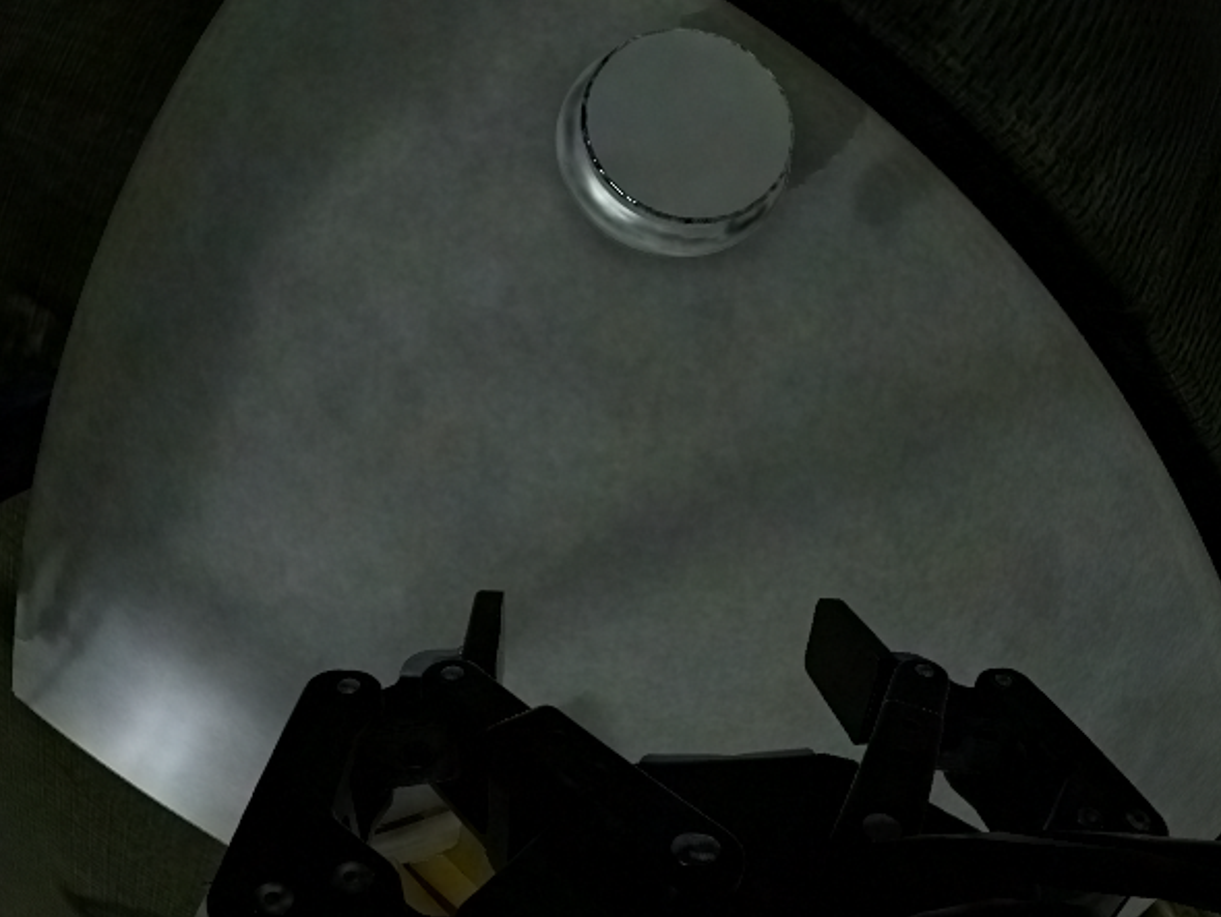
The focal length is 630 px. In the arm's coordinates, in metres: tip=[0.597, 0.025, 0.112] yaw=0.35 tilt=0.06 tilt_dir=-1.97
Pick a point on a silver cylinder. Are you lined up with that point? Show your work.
Silver cylinder: at (690, 110)
Spot straight below the gripper: (630, 494)
Offset right in the picture ≈ 0.004 m
Offset up in the picture ≈ 0.139 m
Picture right, in the arm's axes = (cos(yaw), sin(yaw)) = (cos(0.35), sin(0.35)) = (0.939, 0.343)
Picture up, in the arm's axes = (-sin(yaw), cos(yaw)) = (-0.343, 0.939)
Move = offset right × picture right + offset up × picture up = 0.004 × (0.939, 0.343) + 0.139 × (-0.343, 0.939) = (-0.044, 0.132) m
New position = tip + move = (0.597, 0.025) + (-0.044, 0.132) = (0.553, 0.157) m
Distance to move = √((-0.044)² + 0.132²) = 0.139 m
Lined up (within 0.02 m)? 0.139 ≥ 0.02, so no
